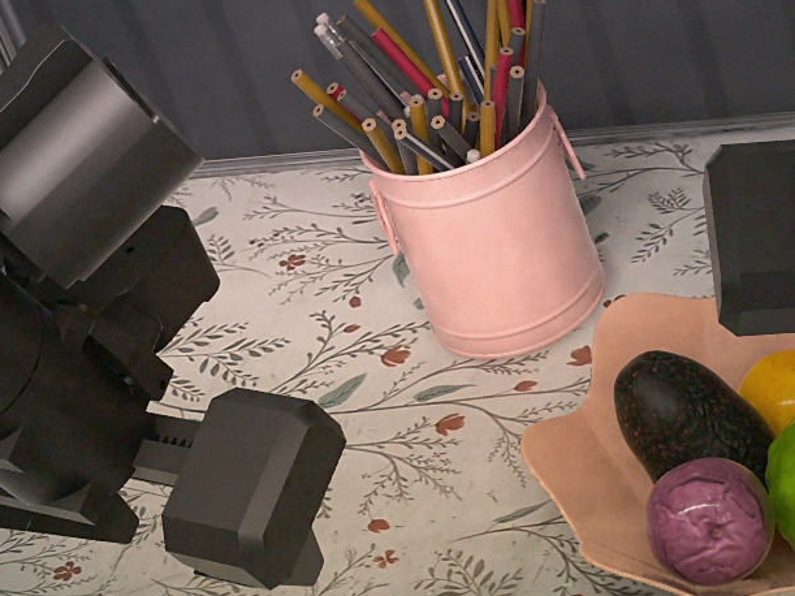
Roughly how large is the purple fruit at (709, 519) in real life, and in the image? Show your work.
Physical size ≈ 5.4 cm
Opposite edges: (709, 457), (709, 586)
Size in pixels = 586 - 457 = 129 px
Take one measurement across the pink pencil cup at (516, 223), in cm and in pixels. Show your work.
Physical size ≈ 9.1 cm
Opposite edges: (407, 266), (578, 199)
Size in pixels = √((578 - 407)² + (266 - 199)²) = 184 px
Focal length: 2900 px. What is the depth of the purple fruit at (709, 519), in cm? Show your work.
Depth = focal length × physical size / size in pixels = 2900 × 5.4 / 129 = 121.4 cm
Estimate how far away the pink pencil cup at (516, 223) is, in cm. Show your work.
Depth = focal length × physical size / size in pixels = 2900 × 9.1 / 184 = 143.4 cm
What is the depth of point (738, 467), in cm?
120.3
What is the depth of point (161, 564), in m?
1.418
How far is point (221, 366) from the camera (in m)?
1.538
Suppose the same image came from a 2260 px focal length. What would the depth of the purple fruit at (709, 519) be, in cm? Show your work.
Depth = focal length × physical size / size in pixels = 2260 × 5.4 / 129 = 94.6 cm
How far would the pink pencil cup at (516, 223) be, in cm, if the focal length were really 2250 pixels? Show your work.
Depth = focal length × physical size / size in pixels = 2250 × 9.1 / 184 = 111.3 cm
